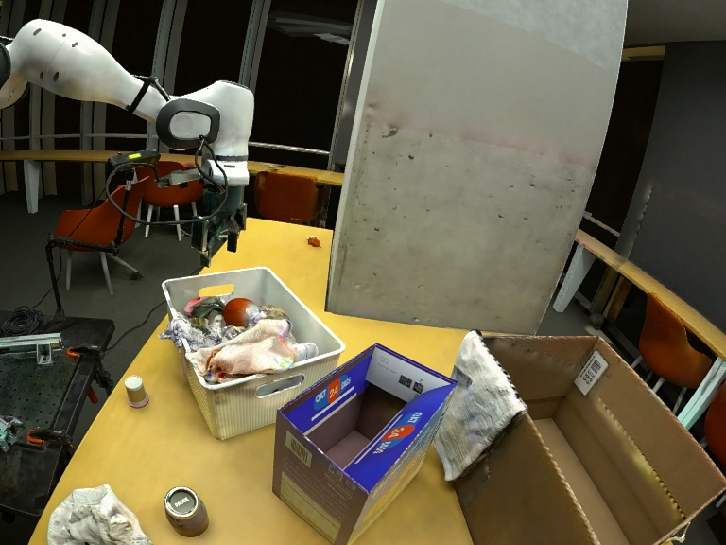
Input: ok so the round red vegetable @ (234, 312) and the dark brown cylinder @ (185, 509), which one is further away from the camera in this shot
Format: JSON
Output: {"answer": "round red vegetable"}
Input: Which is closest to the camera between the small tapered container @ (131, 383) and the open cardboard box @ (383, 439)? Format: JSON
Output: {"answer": "open cardboard box"}
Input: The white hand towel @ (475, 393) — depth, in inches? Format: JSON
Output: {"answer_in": 21.0}
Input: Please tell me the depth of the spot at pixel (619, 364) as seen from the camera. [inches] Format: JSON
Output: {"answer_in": 23.9}
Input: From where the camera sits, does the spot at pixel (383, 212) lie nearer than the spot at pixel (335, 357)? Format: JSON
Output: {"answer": false}
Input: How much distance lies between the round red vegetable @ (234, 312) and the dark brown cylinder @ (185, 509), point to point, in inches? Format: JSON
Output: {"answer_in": 15.6}
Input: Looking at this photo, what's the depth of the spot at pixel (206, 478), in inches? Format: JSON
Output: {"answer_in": 20.0}
